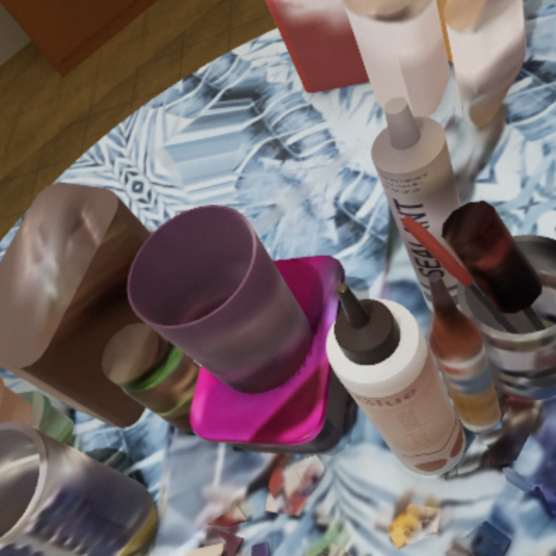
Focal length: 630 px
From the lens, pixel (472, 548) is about 0.45 m away.
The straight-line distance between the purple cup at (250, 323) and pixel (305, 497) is 0.18 m.
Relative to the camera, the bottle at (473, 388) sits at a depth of 0.42 m.
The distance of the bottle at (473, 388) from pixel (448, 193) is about 0.13 m.
